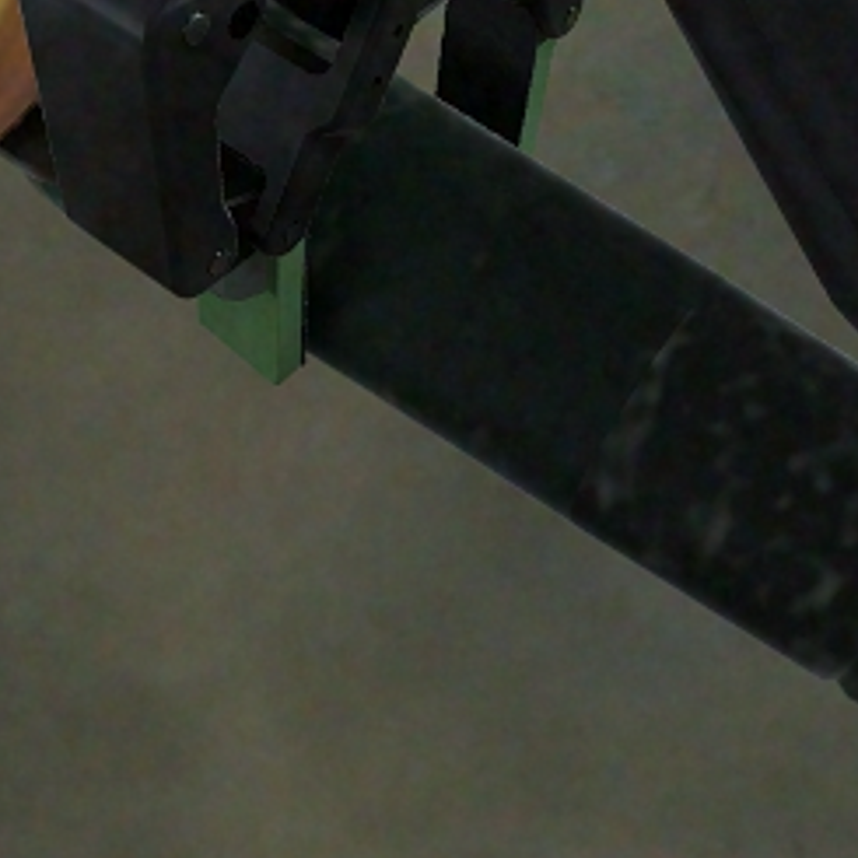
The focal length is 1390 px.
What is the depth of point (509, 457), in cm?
25.7
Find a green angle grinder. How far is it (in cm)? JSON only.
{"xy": [723, 509], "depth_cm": 23.9}
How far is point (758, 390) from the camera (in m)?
0.240
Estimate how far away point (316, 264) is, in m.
0.265
